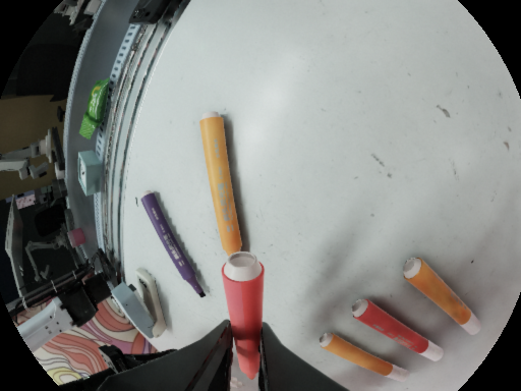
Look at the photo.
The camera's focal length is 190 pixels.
Prompt: Before approaching the green snack bag at [94, 104], how far must I move horizontally and vertically to be lined up? I need it in m. Reply in plain English.
Response: It needs 0.233 meters to the left and 0.205 meters up.

Prompt: move needed by the fingertips to reach the purple pen at [150, 209], gripper frame
I need it in m. Reply in plain English.
Response: The move is 0.101 meters to the left, 0.060 meters up and 0.077 meters forward.

Prompt: Tool tip moves 0.14 meters along its heading. Still short of the green snack bag at [94, 104] afterwards?
Response: no

Prompt: Lining up with the orange pen at [214, 124] — what's the left/right and up/down move for the gripper? I need it in m. Reply in plain English.
Response: Approximately 0.023 meters to the left and 0.120 meters up.

Prompt: How far must the arm move sideways so the gripper is aligned with the stapler at [125, 296]? I need it in m. Reply in plain English.
Response: 0.174 meters to the left.

